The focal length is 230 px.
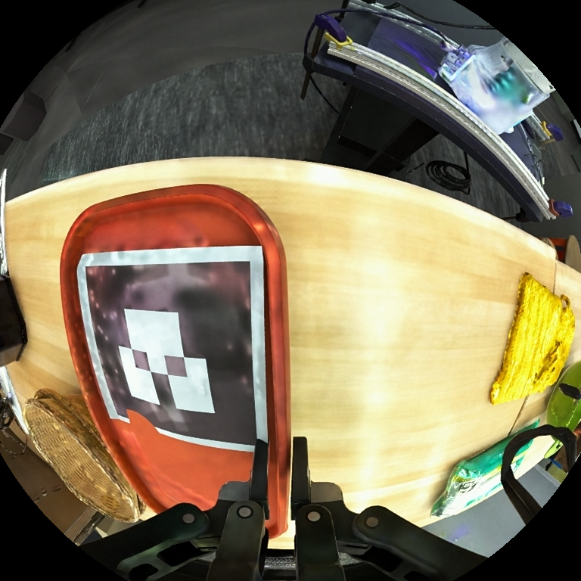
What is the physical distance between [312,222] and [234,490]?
173 mm

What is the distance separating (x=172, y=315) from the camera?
8.0 centimetres

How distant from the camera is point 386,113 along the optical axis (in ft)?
2.866

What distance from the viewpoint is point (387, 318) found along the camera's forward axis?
0.598ft

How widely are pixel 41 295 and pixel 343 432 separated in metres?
0.394

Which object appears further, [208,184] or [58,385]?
[58,385]

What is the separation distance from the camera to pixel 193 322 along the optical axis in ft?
0.265

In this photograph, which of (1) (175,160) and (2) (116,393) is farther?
(1) (175,160)

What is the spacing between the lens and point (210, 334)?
0.082 meters

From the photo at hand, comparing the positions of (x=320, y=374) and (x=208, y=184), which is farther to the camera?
(x=320, y=374)

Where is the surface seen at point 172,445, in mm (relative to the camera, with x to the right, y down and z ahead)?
(-65, 85, 94)

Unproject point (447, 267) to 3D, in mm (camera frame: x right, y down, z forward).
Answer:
(147, -22, 179)

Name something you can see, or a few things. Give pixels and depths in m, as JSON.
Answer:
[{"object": "brown woven basket", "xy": [72, 431], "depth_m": 0.098}, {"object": "red food tub lid", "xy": [163, 306], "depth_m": 0.079}, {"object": "yellow cloth", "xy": [538, 332], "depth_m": 0.184}]

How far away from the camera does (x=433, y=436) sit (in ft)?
0.666

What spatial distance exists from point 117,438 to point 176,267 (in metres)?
0.126

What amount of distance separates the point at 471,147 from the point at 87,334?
553 millimetres

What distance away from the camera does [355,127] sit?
34.85 inches

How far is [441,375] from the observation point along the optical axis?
192 mm
